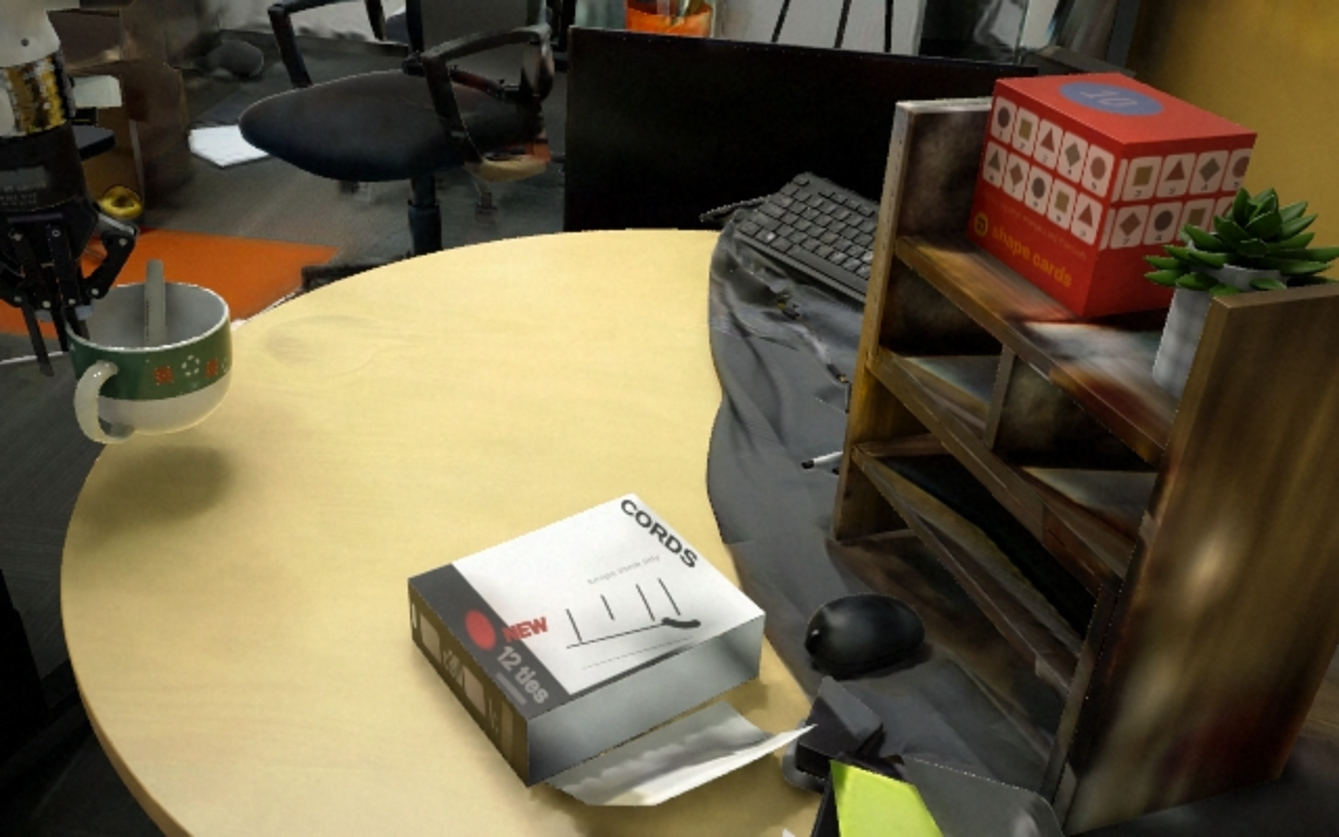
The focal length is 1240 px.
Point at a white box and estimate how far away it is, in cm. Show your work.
Pixel: (542, 609)
Opposite edges: (474, 719), (742, 593)
Size in the image = √((742 − 474)² + (719 − 593)²) = 296 px
Actual size ≈ 19.3 cm
Distance from the camera = focal length × actual size / size in the image = 1240 × 19.3 / 296 = 80.9 cm
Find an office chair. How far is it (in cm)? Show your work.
Pixel: (461, 78)
Opposite edges: (255, 148), (547, 148)
Size in the image = 547 − 255 = 292 px
Actual size ≈ 57.1 cm
Distance from the camera = focal length × actual size / size in the image = 1240 × 57.1 / 292 = 242.5 cm
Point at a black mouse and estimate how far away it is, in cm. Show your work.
Pixel: (881, 637)
Opposite edges: (806, 634), (924, 634)
Size in the image = 924 − 806 = 118 px
Actual size ≈ 8.5 cm
Distance from the camera = focal length × actual size / size in the image = 1240 × 8.5 / 118 = 89.3 cm
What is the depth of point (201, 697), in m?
0.801
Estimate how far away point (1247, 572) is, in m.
0.666
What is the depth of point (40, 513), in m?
2.143
